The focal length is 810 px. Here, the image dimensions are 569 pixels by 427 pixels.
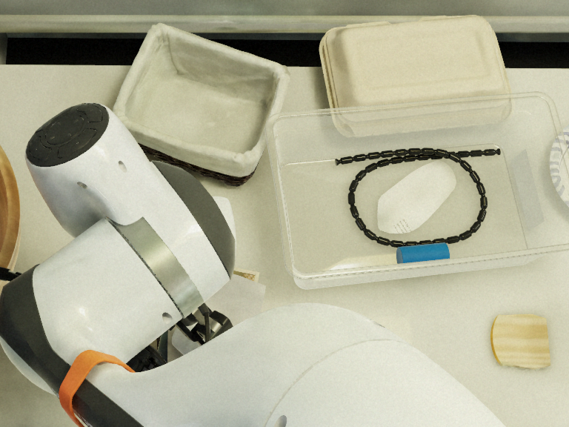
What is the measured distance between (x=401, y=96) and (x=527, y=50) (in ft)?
1.51

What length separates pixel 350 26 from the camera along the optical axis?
106.6 centimetres

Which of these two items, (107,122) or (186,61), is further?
(186,61)

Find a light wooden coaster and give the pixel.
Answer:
(519, 339)

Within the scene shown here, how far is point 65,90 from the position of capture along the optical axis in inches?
41.13

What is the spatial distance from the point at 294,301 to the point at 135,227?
44.4 centimetres

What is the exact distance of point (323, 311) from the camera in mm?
403

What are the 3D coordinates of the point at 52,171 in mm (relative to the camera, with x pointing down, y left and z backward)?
(-30, 166, -572)

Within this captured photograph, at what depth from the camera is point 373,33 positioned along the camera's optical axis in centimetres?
103.1

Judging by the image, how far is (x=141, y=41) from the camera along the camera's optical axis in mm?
1292

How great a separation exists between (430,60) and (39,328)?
66.6 centimetres

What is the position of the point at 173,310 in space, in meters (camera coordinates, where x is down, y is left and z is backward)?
(0.070, 0.079, -0.572)

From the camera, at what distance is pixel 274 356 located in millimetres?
379

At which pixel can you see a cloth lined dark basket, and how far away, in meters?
[171,84], 1.053 meters

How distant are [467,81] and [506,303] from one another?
0.920 ft

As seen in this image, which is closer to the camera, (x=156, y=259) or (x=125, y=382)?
(x=125, y=382)

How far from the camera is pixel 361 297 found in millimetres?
990

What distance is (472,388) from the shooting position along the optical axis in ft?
3.17

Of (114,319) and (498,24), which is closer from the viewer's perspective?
(114,319)
